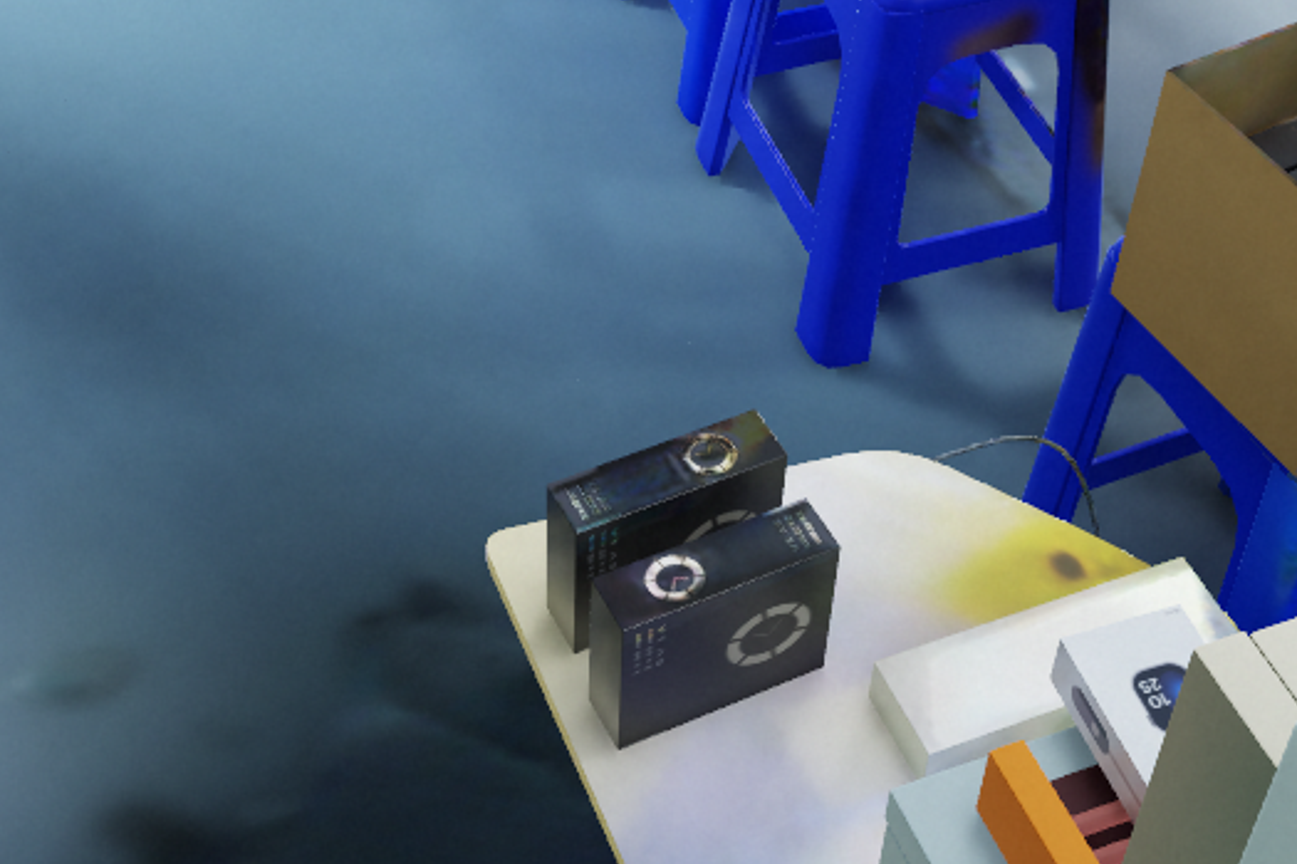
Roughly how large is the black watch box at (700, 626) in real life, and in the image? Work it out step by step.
Actual span ≈ 16.8 cm
Edges: (589, 671), (836, 572)
Span in the image = √((836 − 589)² + (671 − 572)²) = 266 px
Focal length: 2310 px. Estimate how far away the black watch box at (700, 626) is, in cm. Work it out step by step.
Depth = focal length × actual span ÷ span in the image = 2310 × 16.8 ÷ 266 = 145.9 cm
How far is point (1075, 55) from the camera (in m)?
2.362
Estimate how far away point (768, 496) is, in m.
1.516
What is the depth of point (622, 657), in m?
1.412
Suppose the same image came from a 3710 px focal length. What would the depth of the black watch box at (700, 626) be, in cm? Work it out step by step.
Depth = focal length × actual span ÷ span in the image = 3710 × 16.8 ÷ 266 = 234.3 cm
